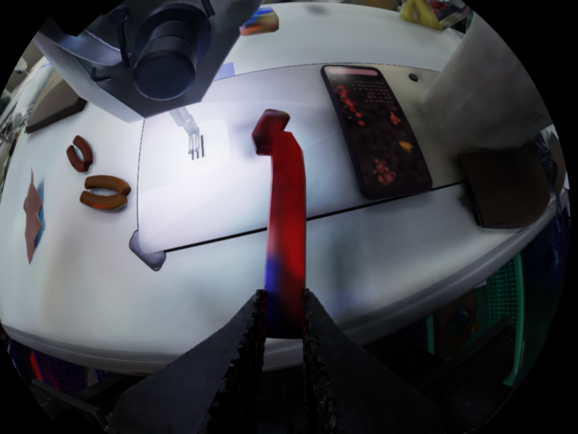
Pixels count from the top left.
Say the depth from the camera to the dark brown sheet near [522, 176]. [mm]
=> Roughly 165 millimeters
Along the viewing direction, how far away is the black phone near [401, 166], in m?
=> Roughly 0.168 meters
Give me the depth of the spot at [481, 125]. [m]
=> Roughly 0.134 meters
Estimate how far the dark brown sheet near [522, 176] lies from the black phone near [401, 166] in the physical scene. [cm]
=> Roughly 22.4 centimeters
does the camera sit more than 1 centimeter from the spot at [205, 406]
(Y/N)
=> Y
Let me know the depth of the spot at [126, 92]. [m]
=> Roughly 0.070 meters
